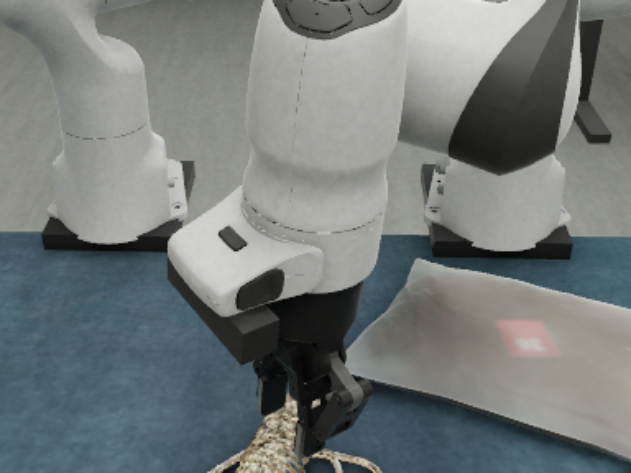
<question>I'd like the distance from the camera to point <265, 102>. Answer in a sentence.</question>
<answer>That's 476 mm.</answer>
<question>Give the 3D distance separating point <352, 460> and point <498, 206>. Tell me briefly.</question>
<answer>About 401 mm.</answer>
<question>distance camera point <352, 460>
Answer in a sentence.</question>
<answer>That's 844 mm.</answer>
